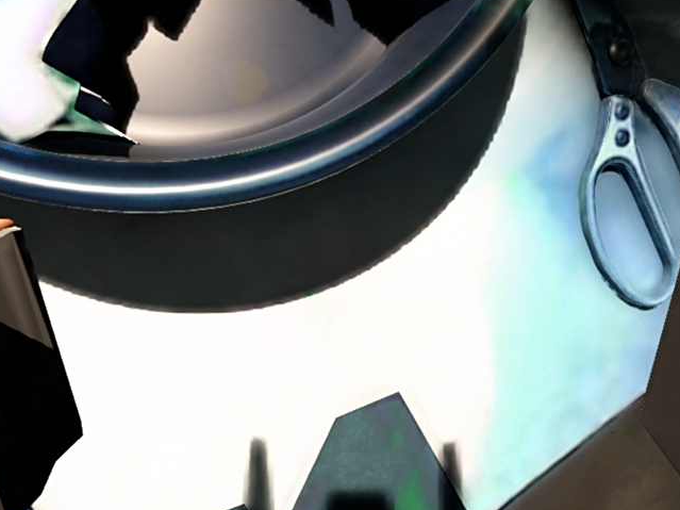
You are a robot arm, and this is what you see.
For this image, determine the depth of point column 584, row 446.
approx. 27.7 centimeters

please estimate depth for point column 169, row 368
approx. 23.8 centimeters

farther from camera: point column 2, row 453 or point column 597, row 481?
point column 597, row 481

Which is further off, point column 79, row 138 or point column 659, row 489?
point column 659, row 489

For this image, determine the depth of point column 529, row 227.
approx. 26.7 centimeters

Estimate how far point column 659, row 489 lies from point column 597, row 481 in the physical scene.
approx. 3.8 centimeters

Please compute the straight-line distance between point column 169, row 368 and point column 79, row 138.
approx. 9.8 centimeters

